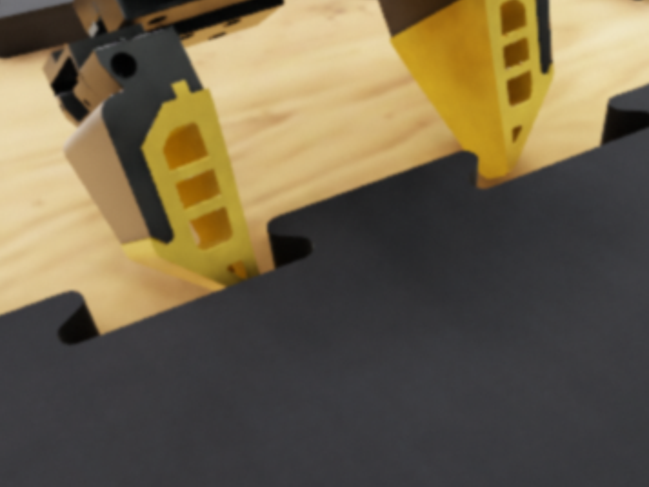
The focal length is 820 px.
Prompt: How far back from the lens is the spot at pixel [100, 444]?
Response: 18.5cm

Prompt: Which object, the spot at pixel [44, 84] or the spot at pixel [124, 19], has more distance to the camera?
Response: The spot at pixel [44, 84]

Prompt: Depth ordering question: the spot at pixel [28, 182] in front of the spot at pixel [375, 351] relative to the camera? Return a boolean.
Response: False

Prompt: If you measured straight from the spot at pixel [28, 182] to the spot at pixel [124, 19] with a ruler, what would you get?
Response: 9.2cm

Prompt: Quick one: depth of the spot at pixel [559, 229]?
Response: 22.1cm

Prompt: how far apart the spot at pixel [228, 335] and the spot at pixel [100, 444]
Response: 3.9cm

